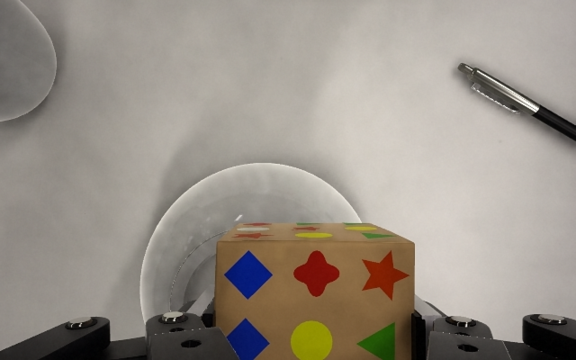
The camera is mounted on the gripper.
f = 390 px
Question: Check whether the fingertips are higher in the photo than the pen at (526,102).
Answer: no

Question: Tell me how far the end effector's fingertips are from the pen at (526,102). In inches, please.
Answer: 8.5 inches

